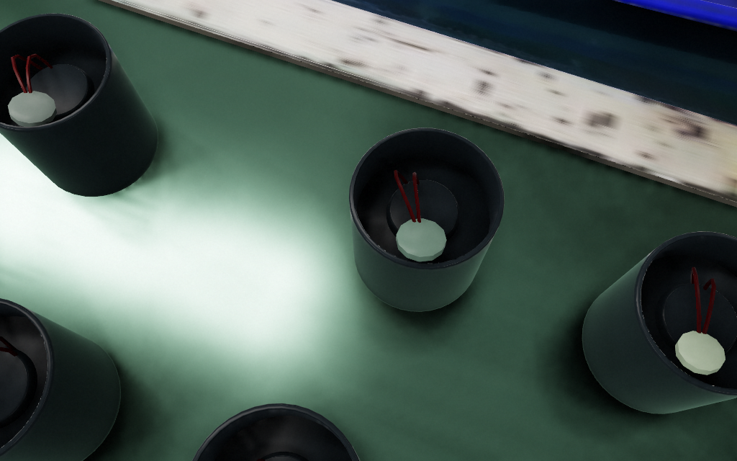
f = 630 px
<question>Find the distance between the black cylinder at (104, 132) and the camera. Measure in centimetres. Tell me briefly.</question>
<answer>Measured from the camera, the black cylinder at (104, 132) is 28.9cm away.</answer>
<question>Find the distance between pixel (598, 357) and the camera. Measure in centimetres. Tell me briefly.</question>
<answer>Measured from the camera, pixel (598, 357) is 27.8cm away.</answer>
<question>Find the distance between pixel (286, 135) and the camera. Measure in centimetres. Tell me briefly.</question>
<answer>Measured from the camera, pixel (286, 135) is 34.4cm away.</answer>
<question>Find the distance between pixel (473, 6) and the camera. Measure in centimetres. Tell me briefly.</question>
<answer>Measured from the camera, pixel (473, 6) is 37.1cm away.</answer>
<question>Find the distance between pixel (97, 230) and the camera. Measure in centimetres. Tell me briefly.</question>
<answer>Measured from the camera, pixel (97, 230) is 32.4cm away.</answer>
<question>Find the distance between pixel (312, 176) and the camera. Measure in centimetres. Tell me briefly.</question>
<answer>Measured from the camera, pixel (312, 176) is 33.5cm away.</answer>
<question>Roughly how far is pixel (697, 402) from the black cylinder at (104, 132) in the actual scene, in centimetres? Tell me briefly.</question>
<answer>Pixel (697, 402) and the black cylinder at (104, 132) are 27.7cm apart.</answer>
